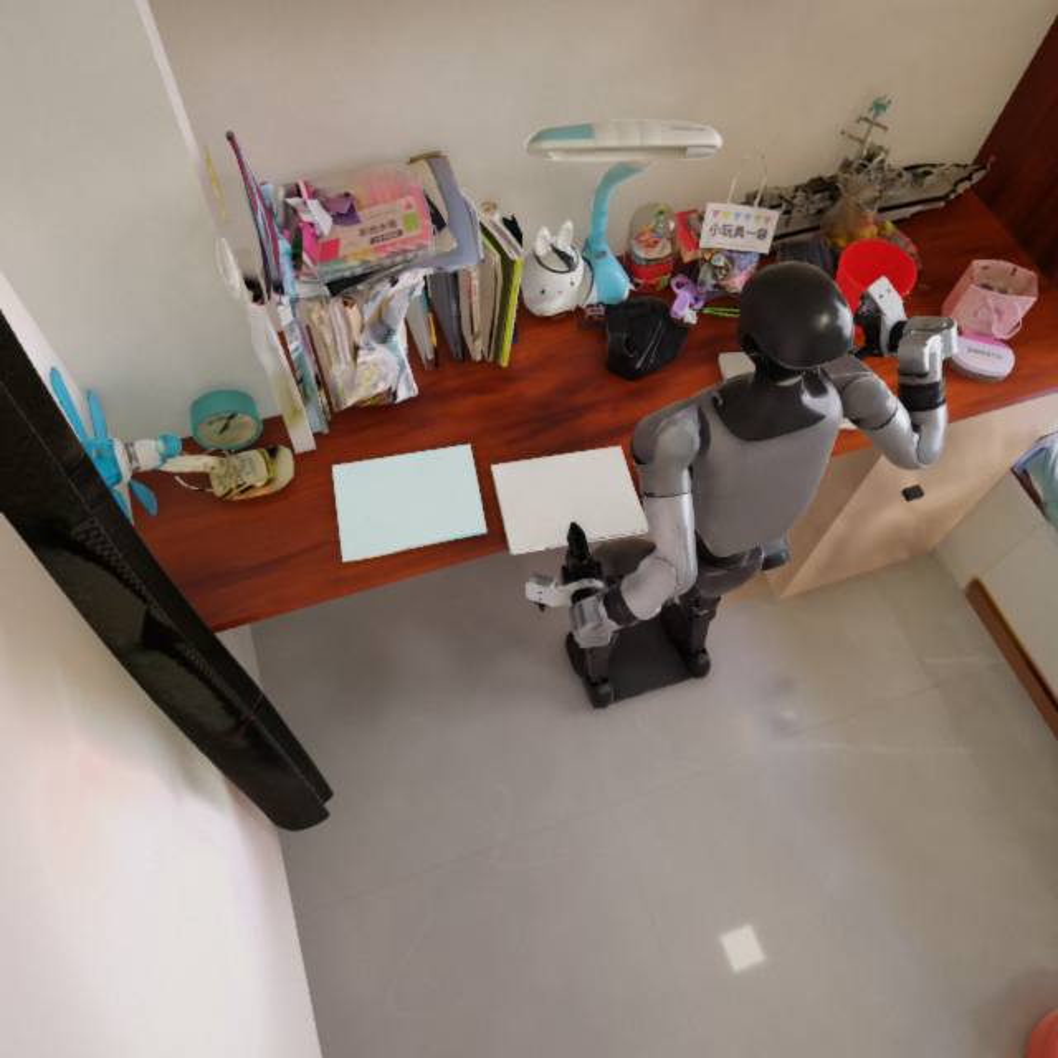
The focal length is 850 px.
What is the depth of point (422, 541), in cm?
138.7
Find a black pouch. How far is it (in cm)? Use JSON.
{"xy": [637, 339], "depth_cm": 156.7}
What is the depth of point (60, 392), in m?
1.16
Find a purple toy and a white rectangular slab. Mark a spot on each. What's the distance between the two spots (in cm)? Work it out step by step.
Purple toy: pixel (685, 288), depth ~ 163.8 cm
White rectangular slab: pixel (543, 513), depth ~ 141.6 cm
Gap in the image plane ~ 51.5 cm
Depth gap = 163.8 - 141.6 = 22.2 cm
Distance = sqrt(gap in the image plane**2 + depth gap**2) = sqrt(51.5**2 + 22.2**2) = 56.1 cm
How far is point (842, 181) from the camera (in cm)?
168.0
